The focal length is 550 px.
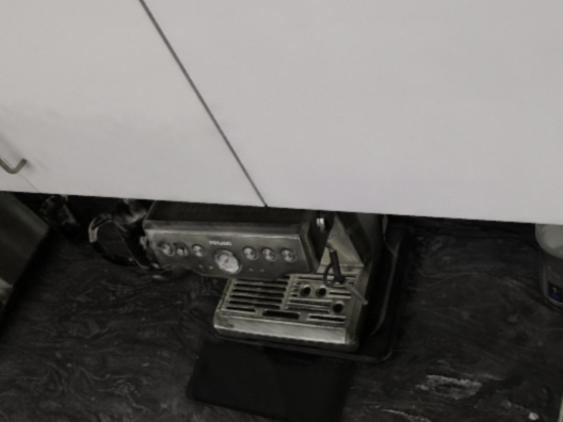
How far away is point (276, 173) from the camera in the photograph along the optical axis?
606 millimetres

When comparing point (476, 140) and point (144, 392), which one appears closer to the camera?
point (476, 140)

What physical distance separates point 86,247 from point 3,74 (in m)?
0.902

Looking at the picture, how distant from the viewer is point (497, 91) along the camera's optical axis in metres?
0.417

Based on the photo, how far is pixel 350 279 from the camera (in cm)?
102.6

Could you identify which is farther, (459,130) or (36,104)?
(36,104)

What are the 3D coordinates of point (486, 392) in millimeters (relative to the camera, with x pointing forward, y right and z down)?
(883, 332, 294)

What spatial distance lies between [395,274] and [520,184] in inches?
22.94

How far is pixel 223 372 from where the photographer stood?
1.082m

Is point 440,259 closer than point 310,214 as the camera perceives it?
No

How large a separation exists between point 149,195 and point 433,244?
596 millimetres

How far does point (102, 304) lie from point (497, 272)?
0.889 m

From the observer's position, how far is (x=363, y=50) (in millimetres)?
431

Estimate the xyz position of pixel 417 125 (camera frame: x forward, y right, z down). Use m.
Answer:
(0.475, 0.118, -0.074)

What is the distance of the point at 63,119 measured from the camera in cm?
67.1

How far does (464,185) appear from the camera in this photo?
517 mm

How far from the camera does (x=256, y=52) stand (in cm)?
47.3
